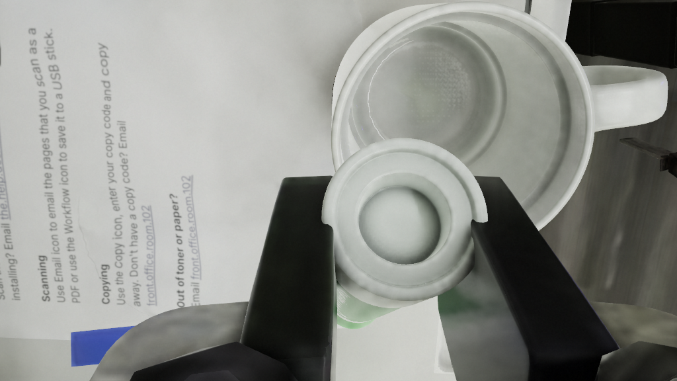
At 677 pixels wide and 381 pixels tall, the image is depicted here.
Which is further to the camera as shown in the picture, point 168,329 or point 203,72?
point 203,72

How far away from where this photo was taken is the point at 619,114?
7.78 inches

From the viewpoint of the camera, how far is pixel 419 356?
0.347 metres

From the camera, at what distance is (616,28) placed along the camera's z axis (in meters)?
0.819

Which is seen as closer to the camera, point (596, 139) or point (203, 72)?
point (203, 72)

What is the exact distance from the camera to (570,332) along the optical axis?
4.5cm

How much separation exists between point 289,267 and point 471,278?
0.021 metres

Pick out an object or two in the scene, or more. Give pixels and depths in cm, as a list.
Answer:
- green marker (409, 204): 6.8 cm

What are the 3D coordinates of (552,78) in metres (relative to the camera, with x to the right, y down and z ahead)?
(0.075, -0.039, 0.198)

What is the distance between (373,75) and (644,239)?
1.353 m

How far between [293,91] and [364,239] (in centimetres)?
23.8

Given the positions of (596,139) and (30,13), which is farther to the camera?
(596,139)

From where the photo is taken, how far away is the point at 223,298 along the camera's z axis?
0.335 meters

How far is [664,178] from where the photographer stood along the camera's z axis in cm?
134.3

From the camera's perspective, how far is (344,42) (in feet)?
0.938

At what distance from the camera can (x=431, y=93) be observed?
275 mm

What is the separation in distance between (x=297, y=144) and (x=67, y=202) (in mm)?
134

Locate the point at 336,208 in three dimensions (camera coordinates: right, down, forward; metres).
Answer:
(0.000, 0.002, 0.063)
